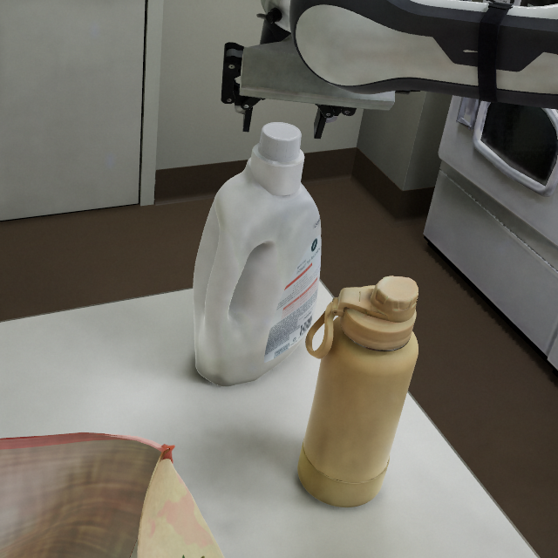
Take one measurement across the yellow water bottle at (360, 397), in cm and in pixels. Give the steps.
Real span ~ 8.8 cm
Edge pixels: (315, 385), (402, 408)
Span in pixels = sqrt((402 - 315)**2 + (408 - 385)**2) = 90 px
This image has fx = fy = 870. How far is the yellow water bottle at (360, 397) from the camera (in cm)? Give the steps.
Distance from the camera = focal length * real span / span in pixels = 870 * 8.8 / 90 = 85.1 cm
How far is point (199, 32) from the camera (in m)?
2.802
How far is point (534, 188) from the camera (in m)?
2.435
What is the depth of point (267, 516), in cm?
89.0
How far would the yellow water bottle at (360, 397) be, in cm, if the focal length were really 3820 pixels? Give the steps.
Distance from the camera = focal length * real span / span in pixels = 3820 * 8.8 / 90 = 373.5 cm
